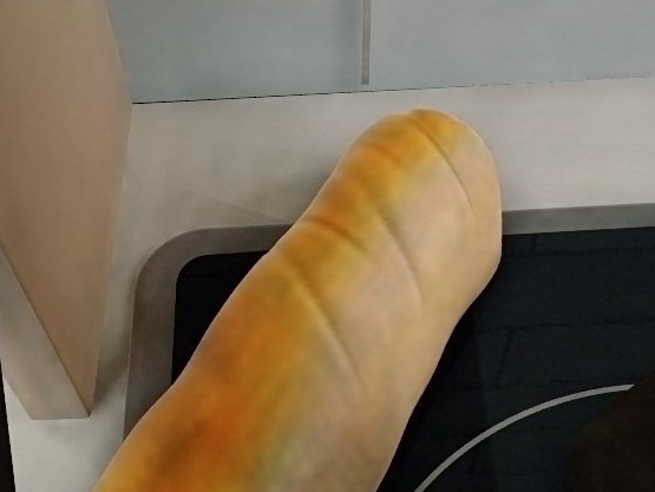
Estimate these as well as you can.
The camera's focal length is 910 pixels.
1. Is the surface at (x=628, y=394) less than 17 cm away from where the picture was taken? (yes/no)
yes
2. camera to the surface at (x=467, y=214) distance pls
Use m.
0.142
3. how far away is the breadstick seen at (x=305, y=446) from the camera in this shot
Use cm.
11.6
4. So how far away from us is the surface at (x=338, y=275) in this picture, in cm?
12.8
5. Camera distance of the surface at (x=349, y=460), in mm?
120
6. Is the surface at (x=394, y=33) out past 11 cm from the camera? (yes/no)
yes
